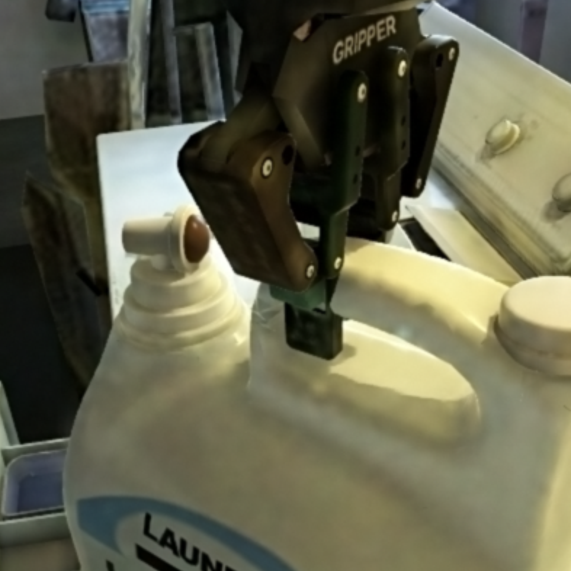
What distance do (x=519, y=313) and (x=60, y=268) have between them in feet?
5.061

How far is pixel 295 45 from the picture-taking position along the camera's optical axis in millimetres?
232

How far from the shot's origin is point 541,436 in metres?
0.254

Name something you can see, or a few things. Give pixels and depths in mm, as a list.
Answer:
- appliance knob (568, 196): 950 mm

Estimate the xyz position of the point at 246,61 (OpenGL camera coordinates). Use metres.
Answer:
(-0.012, 0.065, -0.240)

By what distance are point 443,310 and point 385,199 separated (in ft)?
0.169

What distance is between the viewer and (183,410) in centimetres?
33.5

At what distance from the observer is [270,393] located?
0.318 meters

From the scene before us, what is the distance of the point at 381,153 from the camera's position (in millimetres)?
286

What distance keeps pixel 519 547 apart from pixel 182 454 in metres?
0.134

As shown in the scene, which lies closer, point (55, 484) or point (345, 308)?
point (345, 308)

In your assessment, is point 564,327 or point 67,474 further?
point 67,474

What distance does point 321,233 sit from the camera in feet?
0.887

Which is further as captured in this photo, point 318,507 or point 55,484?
point 55,484

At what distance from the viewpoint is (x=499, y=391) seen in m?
0.259

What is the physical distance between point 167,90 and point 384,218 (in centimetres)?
141.2

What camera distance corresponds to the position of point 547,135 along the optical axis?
3.494 ft

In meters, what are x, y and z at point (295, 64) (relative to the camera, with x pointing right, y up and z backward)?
(0.003, 0.062, -0.233)
